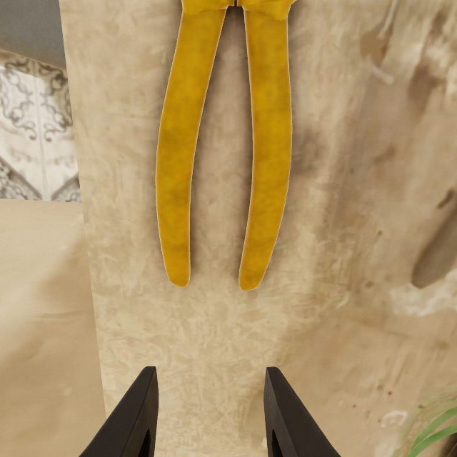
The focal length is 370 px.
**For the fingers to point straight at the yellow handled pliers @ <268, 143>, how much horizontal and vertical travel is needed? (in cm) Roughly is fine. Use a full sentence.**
Relative to where the gripper currently aims, the yellow handled pliers @ <268, 143> lie 2 cm right and 5 cm up.

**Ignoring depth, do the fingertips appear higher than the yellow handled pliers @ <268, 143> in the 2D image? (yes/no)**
No.

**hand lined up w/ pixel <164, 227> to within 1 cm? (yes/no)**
No

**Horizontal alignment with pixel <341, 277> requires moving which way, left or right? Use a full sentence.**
Compared with the jaws, pixel <341, 277> is off to the right.

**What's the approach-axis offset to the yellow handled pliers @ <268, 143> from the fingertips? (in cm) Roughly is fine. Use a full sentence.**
The fingertips would come level with the yellow handled pliers @ <268, 143> after a forward move of 7 cm.

